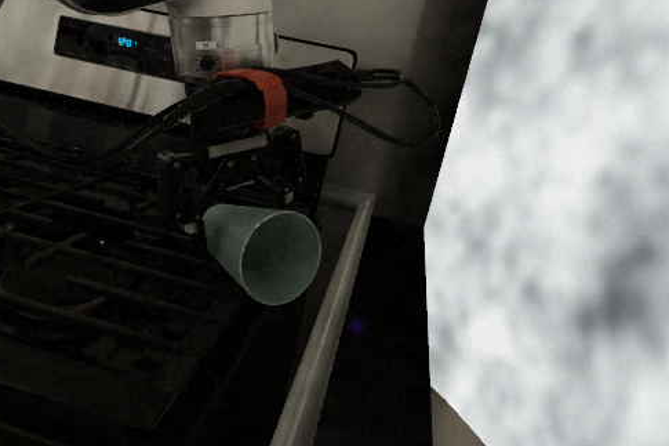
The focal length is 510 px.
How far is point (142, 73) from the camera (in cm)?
84.3
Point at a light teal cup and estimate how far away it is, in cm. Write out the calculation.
Pixel: (276, 274)
Edge pixels: (255, 299), (264, 208)
Size in the image = sqrt((264 - 255)**2 + (299 - 208)**2) = 91 px
Physical size ~ 8.4 cm
Distance from the camera = focal length * physical size / size in the image = 510 * 8.4 / 91 = 47.1 cm
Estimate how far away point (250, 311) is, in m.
0.53
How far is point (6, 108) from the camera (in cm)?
92.1
